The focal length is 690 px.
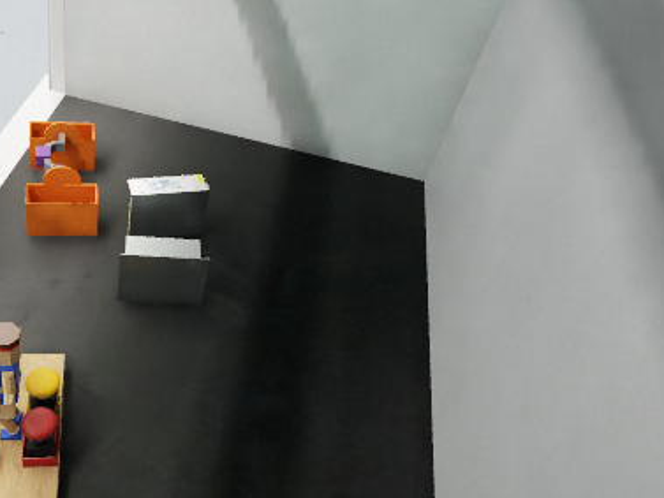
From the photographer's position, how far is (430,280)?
3.921 feet

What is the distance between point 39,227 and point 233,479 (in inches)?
19.75

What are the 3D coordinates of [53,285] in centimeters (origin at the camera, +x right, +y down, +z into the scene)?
(-41.8, 5.6, 98.9)

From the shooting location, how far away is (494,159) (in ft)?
3.368

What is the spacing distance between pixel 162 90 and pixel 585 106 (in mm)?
822

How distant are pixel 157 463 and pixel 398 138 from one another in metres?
0.786

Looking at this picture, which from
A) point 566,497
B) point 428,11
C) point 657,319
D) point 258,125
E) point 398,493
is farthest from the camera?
point 258,125

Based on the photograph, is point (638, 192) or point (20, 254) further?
point (20, 254)

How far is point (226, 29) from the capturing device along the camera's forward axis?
1.227m

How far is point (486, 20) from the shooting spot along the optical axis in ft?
3.925

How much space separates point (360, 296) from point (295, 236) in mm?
161

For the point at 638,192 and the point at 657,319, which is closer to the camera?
the point at 657,319

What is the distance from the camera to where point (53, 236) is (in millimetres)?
1059

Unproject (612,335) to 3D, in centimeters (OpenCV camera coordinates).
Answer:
(22.6, 7.1, 60.9)

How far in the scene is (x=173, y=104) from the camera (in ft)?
4.388

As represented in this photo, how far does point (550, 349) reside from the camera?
0.709 m

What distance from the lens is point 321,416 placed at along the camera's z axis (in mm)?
957
